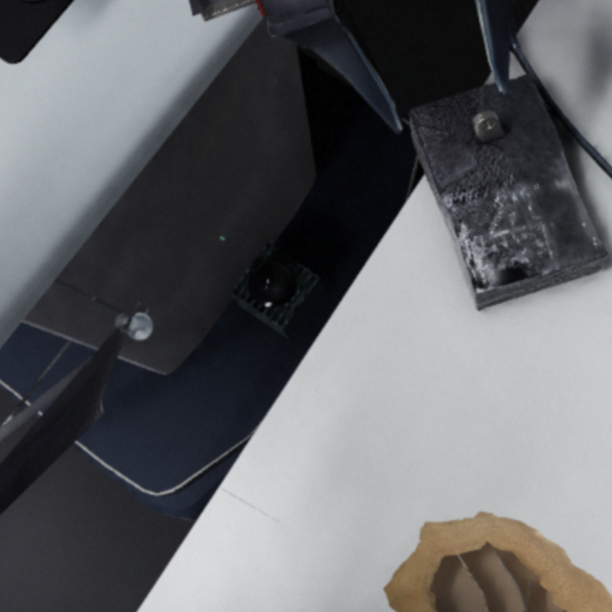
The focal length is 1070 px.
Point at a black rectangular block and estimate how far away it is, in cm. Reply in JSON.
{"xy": [546, 239], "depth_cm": 51.5}
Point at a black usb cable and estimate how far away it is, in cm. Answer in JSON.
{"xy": [577, 134], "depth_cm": 55.8}
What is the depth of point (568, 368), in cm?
52.1
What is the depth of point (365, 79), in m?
0.457
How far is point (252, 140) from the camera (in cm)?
101.3
